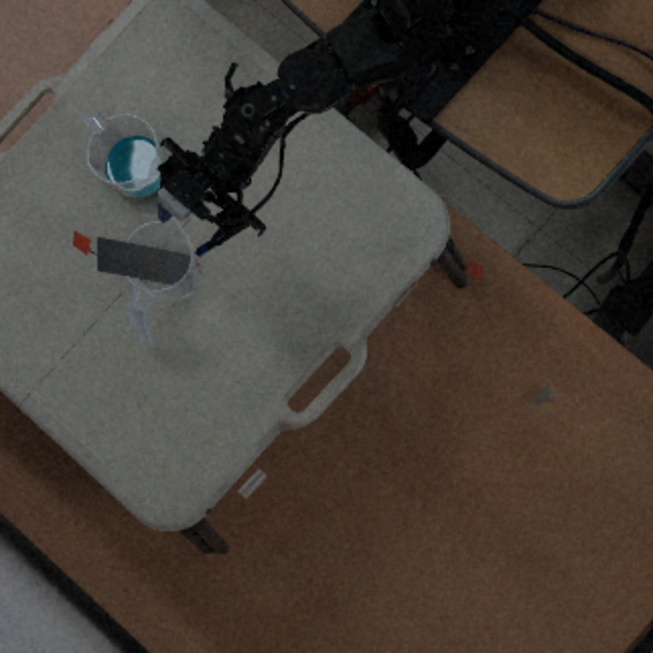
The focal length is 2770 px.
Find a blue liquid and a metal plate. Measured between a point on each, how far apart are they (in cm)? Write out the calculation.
Blue liquid: at (136, 149), depth ≈ 352.6 cm
Metal plate: at (149, 264), depth ≈ 343.6 cm
Gap in the image plane ≈ 14.8 cm
Depth gap = 352.6 − 343.6 = 9.0 cm
Distance = √(gap in the image plane² + depth gap²) = √(14.8² + 9.0²) = 17.3 cm
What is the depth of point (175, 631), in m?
3.58
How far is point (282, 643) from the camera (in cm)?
354.8
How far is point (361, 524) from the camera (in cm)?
357.4
